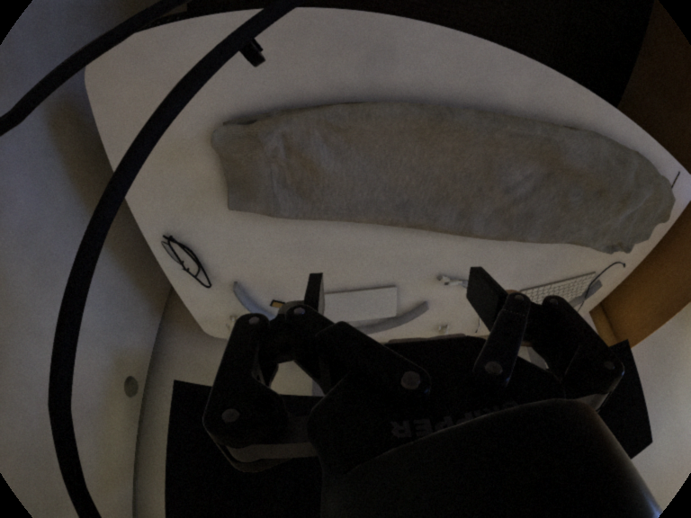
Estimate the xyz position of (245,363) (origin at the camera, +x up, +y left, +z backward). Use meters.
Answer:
(-0.034, 0.033, -0.083)

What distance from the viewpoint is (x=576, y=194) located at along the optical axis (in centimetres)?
33.0

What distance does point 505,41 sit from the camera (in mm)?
721

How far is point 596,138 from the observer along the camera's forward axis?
24.7cm

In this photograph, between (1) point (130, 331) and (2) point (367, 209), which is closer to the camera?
(2) point (367, 209)

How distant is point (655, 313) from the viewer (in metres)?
0.516

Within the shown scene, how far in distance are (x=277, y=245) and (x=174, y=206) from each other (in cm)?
17.8

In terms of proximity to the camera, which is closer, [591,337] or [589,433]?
[589,433]

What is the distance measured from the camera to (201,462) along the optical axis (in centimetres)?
33.7

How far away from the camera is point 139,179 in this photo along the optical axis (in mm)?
316

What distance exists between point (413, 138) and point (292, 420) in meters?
0.290

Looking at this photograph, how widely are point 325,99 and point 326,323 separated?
25.5 centimetres

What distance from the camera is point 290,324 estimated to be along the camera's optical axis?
0.108 m

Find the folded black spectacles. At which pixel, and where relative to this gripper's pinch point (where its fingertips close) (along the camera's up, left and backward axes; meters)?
(166, 245), offset (0.033, 0.328, -0.228)

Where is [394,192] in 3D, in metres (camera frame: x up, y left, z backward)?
(0.086, -0.064, -0.353)

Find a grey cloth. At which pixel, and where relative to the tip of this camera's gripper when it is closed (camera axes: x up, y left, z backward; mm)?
[370, 141], offset (137, 4, -115)

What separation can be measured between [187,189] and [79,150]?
0.338 meters

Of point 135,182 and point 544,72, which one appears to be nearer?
point 544,72

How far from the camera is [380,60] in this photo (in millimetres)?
234
